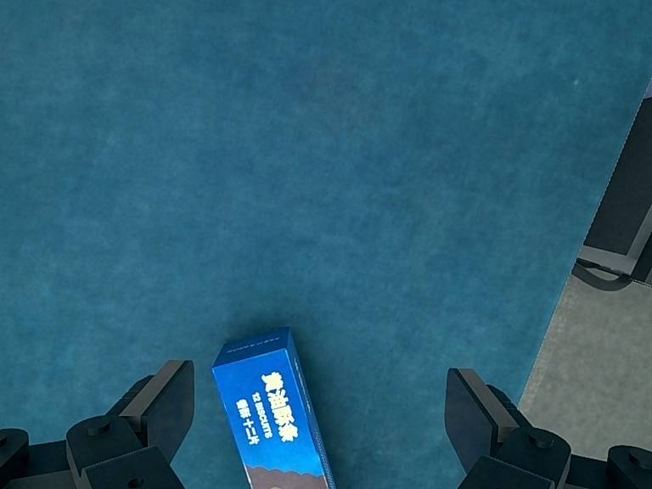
Q1. In which lateral direction, left or right, does pixel (288,435) sit relative to the gripper?
A1. left

Q2. Q: how far are the fingertips from pixel (97,374), in millimeters?
A2. 279 mm

Q3. How far away is pixel (72,193) from the hand's fingertips, in millimeters?
A3. 277 mm

Q4. How far ahead along the tool axis is pixel (288,435) from the TCP, in millimeters?
A4. 151 mm

Q5. For pixel (288,435), give the up-or-down offset from the gripper's boresight in the wrist image. Give it in millimeters.
A5. 108 mm down

